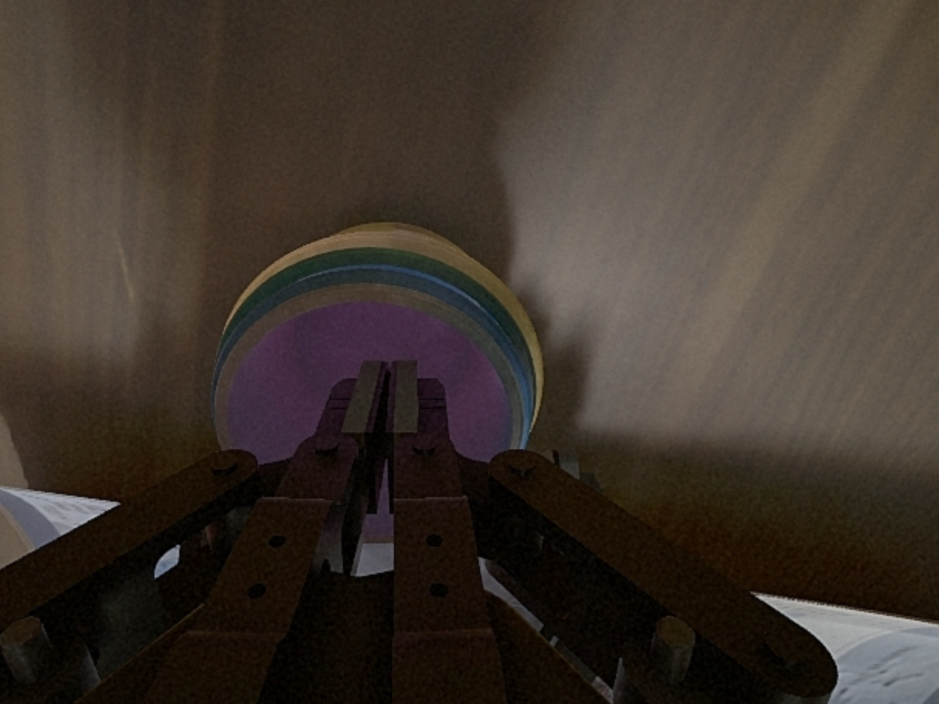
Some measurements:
how far forward must the claw go to be level with the surface at (x=357, y=226)
approx. 4.4 centimetres
Are you pointing at the surface at (x=201, y=161) closely enough that the miss is under 4 centimetres?
no
is the gripper right of the surface at (x=357, y=226)
yes
Work out how far the gripper fingertips are from the surface at (x=833, y=385).
approx. 16.5 centimetres
Compute the distance along the gripper's forward axis from the finger tips to the surface at (x=201, y=161).
approx. 4.5 centimetres
